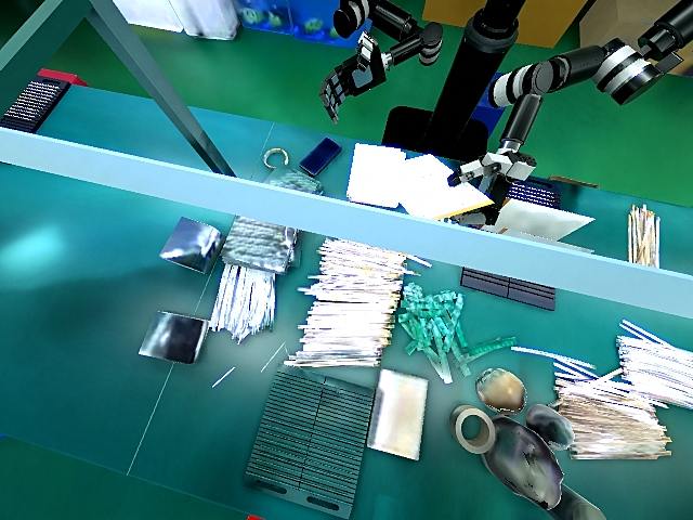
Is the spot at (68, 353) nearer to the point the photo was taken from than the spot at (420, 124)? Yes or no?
Yes

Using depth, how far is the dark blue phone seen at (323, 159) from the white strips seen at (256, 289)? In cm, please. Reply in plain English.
Straight line: 52 centimetres.

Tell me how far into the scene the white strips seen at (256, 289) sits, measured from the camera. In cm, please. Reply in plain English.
About 74 centimetres from the camera.

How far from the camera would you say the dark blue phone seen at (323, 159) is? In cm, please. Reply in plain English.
Around 89 centimetres.

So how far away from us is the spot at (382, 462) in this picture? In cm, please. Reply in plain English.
64 centimetres, roughly.

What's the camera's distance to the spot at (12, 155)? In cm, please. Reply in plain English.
Roughly 31 centimetres from the viewpoint.

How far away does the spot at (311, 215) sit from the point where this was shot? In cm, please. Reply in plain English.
It's 26 centimetres away.

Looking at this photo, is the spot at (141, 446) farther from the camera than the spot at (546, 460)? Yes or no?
Yes

